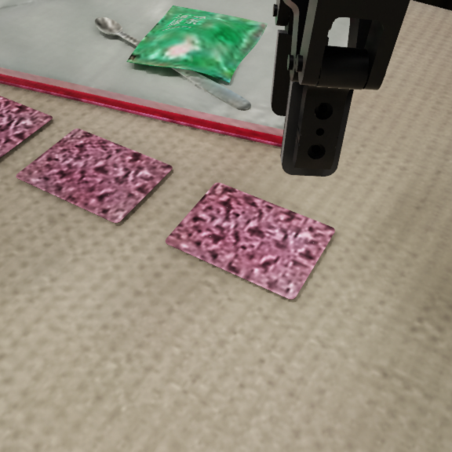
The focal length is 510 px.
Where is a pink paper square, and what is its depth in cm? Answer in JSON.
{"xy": [241, 242], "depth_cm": 30.1}
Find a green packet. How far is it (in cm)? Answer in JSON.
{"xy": [198, 34], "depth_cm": 42.1}
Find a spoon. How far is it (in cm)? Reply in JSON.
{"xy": [224, 94], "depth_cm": 39.1}
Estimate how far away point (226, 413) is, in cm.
23.7
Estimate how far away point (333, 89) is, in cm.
16.9
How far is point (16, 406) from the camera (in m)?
0.238
